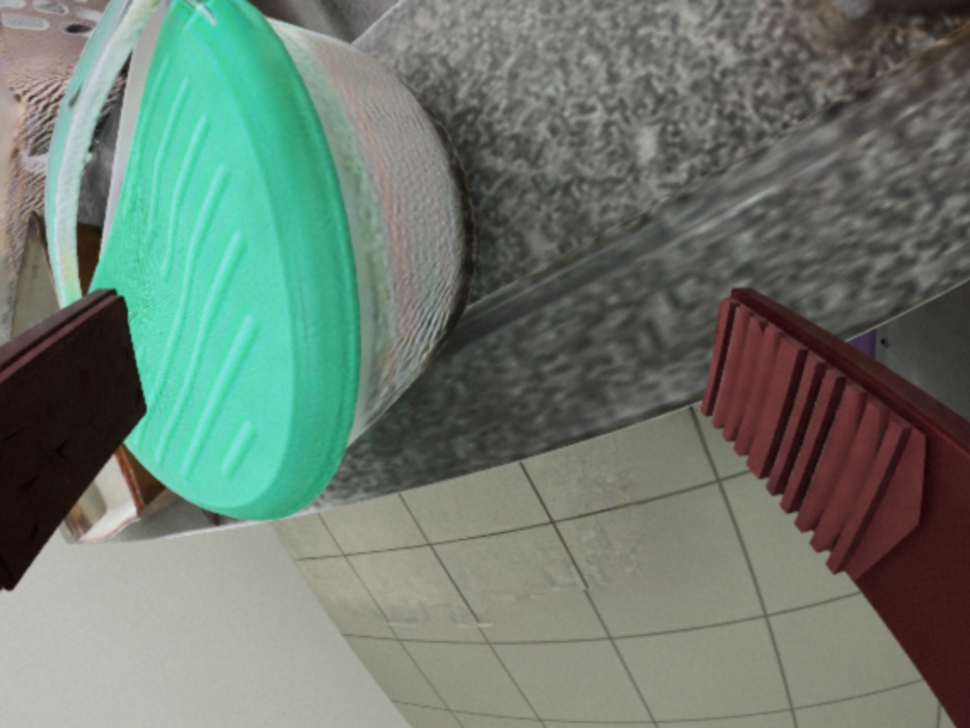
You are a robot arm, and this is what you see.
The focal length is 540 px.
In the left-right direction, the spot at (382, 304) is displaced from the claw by 0.009 meters left.
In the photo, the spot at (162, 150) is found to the left of the gripper.
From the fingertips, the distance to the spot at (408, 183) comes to 0.072 meters.
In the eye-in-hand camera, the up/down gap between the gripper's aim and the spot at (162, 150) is 0.030 meters up.
